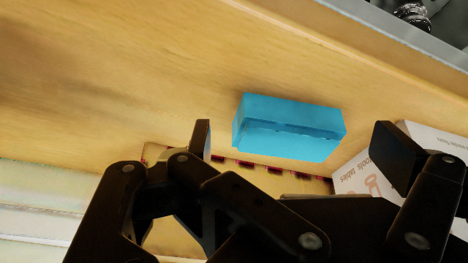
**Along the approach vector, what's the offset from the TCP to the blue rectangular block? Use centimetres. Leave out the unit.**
0.7

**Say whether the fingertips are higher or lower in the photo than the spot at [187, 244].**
Higher.

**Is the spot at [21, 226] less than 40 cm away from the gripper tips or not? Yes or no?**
Yes.

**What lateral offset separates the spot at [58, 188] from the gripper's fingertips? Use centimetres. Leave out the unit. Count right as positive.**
-17.6

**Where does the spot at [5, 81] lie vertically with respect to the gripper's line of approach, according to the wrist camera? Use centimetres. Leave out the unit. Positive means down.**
-2.0

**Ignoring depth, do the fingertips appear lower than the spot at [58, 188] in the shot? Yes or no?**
No.

